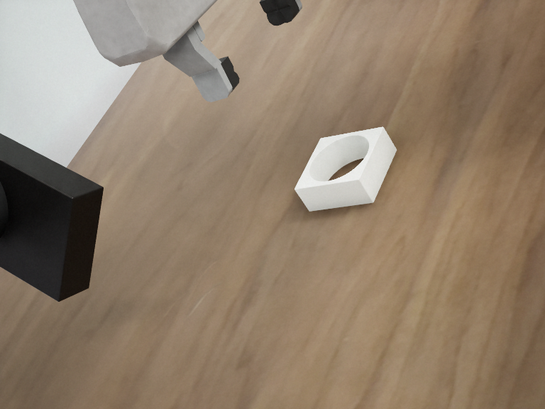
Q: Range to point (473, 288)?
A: roughly 550 mm
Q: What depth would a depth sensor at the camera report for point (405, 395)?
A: roughly 520 mm
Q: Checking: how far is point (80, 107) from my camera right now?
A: roughly 950 mm
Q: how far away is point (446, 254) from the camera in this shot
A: roughly 580 mm
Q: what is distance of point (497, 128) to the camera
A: roughly 640 mm
